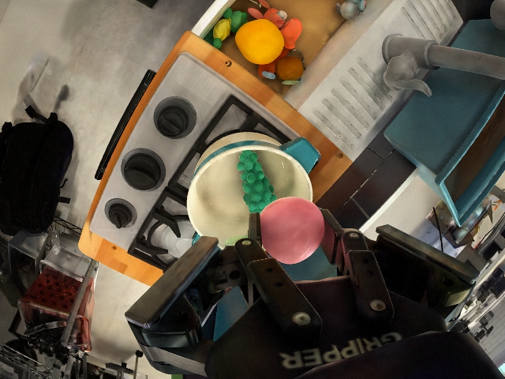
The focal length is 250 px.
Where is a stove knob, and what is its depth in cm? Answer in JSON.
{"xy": [115, 215], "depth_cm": 29.3}
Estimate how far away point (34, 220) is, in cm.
78.8
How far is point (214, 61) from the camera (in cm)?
25.3
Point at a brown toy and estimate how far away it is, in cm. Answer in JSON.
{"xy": [285, 72], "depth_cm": 31.9}
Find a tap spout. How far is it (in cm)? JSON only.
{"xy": [473, 58], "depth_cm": 14.0}
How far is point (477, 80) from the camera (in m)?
0.164
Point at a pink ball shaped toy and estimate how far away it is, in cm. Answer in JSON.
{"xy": [295, 233], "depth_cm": 13.4}
